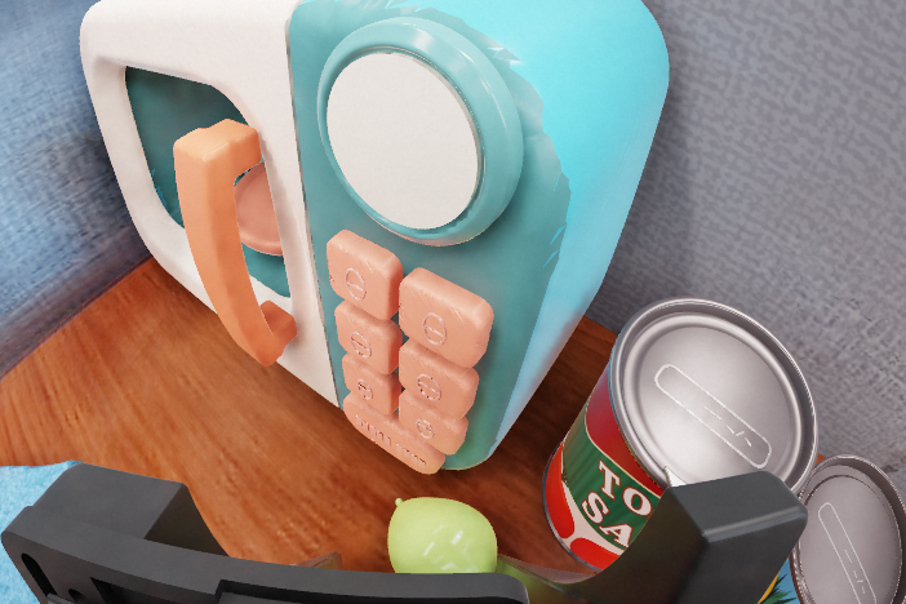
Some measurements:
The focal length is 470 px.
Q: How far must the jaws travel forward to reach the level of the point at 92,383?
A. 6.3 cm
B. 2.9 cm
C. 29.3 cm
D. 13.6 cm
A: A
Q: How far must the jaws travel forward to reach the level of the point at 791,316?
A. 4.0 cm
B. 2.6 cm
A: B
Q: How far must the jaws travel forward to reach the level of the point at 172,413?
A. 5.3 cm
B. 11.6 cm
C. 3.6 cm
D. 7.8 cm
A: A
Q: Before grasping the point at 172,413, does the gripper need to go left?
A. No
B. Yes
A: B
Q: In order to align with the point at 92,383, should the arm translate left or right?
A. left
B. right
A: A
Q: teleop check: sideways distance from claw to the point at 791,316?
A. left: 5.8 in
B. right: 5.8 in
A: B
